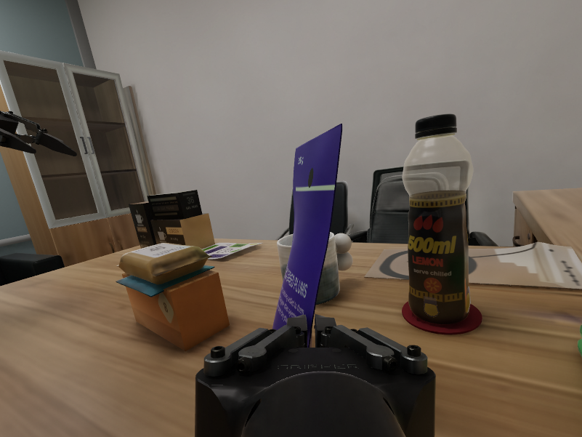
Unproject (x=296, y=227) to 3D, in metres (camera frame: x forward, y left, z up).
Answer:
(0.277, -0.007, -0.011)

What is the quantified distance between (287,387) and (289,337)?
0.206ft

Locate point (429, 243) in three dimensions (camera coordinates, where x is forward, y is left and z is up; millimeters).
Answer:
(298, -152, -29)

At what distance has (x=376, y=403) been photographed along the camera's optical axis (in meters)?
0.071

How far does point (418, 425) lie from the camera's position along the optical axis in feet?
0.299

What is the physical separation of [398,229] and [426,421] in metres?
1.185

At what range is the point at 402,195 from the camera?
3.991 feet

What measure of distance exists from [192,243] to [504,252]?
759 mm

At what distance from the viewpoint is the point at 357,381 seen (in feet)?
0.259

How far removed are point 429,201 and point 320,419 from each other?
0.279 meters

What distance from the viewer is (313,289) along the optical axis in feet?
0.679

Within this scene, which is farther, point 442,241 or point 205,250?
point 205,250

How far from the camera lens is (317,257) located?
20.9 centimetres

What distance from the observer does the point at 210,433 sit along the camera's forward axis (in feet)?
0.316

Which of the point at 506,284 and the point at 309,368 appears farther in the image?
the point at 506,284

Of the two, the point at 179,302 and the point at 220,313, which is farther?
the point at 220,313

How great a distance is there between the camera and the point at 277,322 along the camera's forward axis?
0.262 metres
